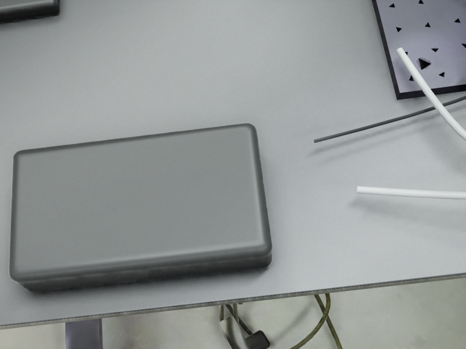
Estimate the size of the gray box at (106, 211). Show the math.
Real size: about 19.7 cm
Edges: (10, 222), (265, 194)
Size in the image = sqrt((265 - 10)^2 + (222 - 194)^2) = 257 px
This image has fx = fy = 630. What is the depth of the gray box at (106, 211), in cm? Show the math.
Distance from the camera = focal length * real size / size in the image = 630 * 19.7 / 257 = 48.3 cm
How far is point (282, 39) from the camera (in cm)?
58.1
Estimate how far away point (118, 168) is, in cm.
49.5
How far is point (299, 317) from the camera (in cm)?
130.3
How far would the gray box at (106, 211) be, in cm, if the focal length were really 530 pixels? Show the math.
Distance from the camera = focal length * real size / size in the image = 530 * 19.7 / 257 = 40.6 cm
